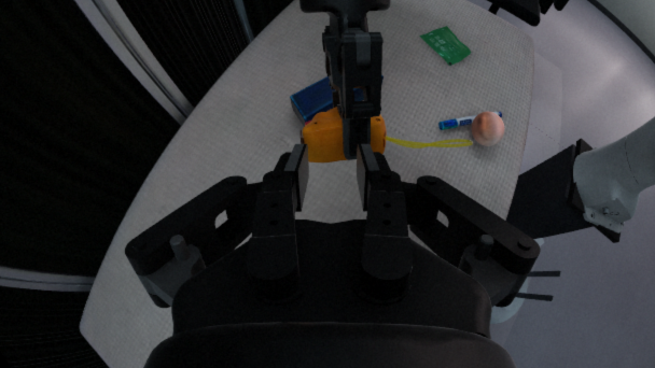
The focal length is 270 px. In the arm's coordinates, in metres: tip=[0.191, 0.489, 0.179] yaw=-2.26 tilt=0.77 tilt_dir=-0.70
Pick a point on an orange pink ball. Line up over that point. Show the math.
Orange pink ball: at (493, 127)
Going straight down, the gripper lands at: (333, 222)
Gap right in the image ≈ 0.265 m
Gap up in the image ≈ 0.135 m
Image right, in the arm's axes = (cos(yaw), sin(yaw)) = (cos(-2.26), sin(-2.26)) = (-0.636, -0.772)
Image up, in the arm's axes = (-sin(yaw), cos(yaw)) = (0.772, -0.636)
Move = gap right × image right + gap up × image up = 0.265 × (-0.636, -0.772) + 0.135 × (0.772, -0.636) = (-0.064, -0.290) m
Goal = tip + move = (0.191, 0.489) + (-0.064, -0.290) = (0.127, 0.199) m
Length of the move = √((-0.064)² + (-0.290)²) = 0.297 m
Lined up before moving (within 0.02 m)? 0.297 ≥ 0.02, so no
